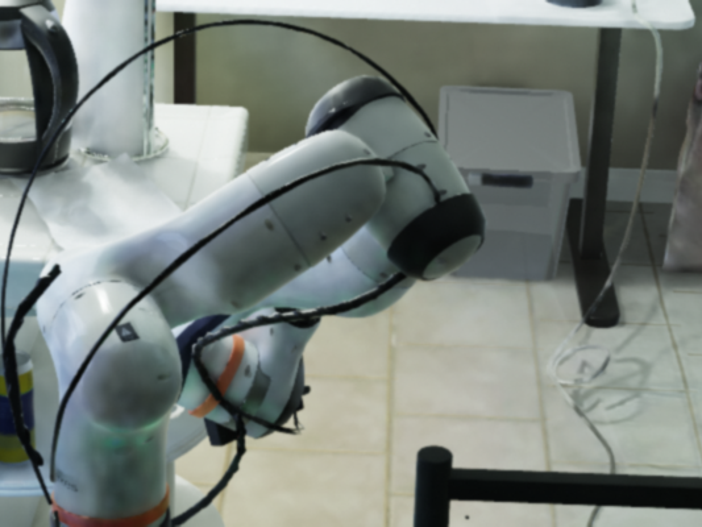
Q: I'm trying to tell which is farther from the camera, the surface at (621,523) or the surface at (459,353).
A: The surface at (459,353)
Q: What's the distance from my viewpoint to the surface at (602,498)?
A: 1.82 m
Q: distance from camera to the surface at (412,315)?
A: 4.52 m
Q: Now find how far the surface at (570,418) is from the surface at (459,353).
A: 0.34 m
Q: Depth of the surface at (595,427) from the viewer?
A: 4.10 m
